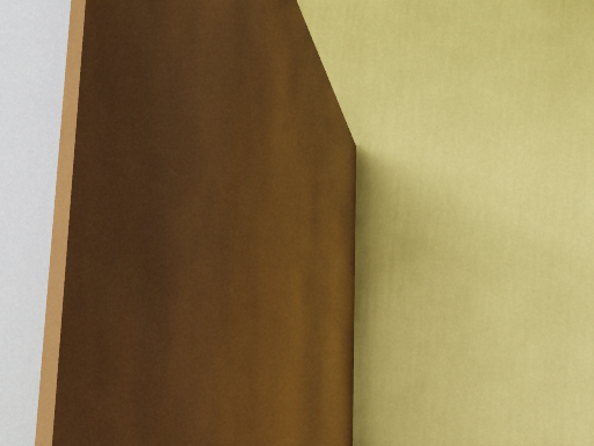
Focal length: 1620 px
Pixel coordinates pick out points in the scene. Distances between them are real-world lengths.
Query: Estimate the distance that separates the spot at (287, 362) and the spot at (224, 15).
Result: About 95 mm
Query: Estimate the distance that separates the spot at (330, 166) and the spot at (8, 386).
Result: About 248 mm
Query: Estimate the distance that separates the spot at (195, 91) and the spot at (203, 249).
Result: About 31 mm
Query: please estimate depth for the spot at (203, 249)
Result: About 320 mm
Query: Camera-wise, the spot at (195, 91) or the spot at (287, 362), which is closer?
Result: The spot at (195, 91)
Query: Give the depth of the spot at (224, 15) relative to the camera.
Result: About 347 mm
